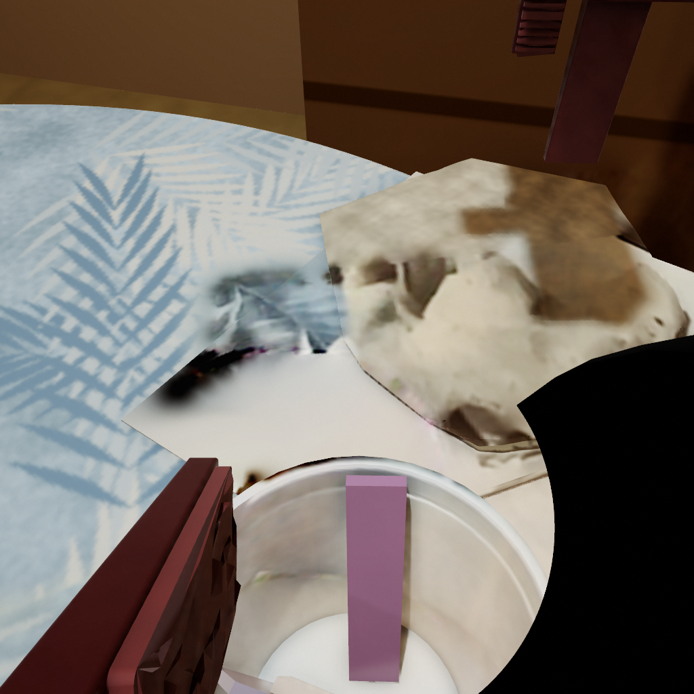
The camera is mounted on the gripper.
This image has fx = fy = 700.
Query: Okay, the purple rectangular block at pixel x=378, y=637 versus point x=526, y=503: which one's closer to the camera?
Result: The purple rectangular block at pixel x=378, y=637.
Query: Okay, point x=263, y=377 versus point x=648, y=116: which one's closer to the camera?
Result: Point x=263, y=377.
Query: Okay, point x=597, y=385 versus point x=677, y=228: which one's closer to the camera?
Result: Point x=597, y=385.
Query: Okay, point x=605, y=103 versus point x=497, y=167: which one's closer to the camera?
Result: Point x=605, y=103.
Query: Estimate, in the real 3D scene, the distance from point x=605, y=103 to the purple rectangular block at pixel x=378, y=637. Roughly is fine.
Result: 22cm.
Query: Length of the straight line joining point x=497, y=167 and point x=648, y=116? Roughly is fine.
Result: 51cm.
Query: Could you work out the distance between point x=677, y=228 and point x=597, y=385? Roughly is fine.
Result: 112cm.
